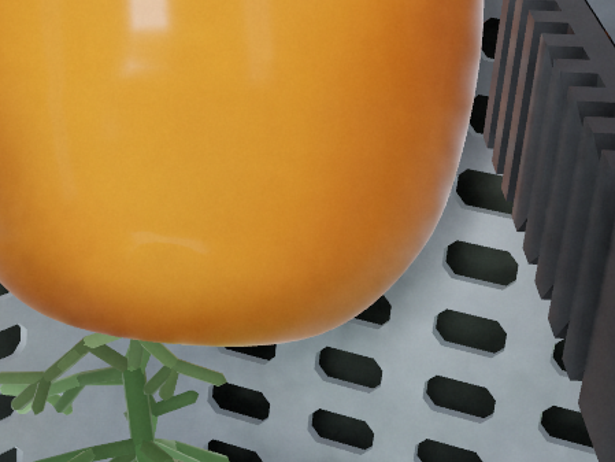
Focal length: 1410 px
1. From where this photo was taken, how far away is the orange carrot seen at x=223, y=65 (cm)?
9.8 cm.
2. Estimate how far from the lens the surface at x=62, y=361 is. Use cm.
12.1 cm.
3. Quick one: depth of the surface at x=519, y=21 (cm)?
8.9 cm.
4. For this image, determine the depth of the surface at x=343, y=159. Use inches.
4.0 in.
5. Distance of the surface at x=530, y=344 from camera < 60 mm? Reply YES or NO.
NO.
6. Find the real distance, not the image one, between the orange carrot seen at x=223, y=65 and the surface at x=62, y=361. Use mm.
36 mm.
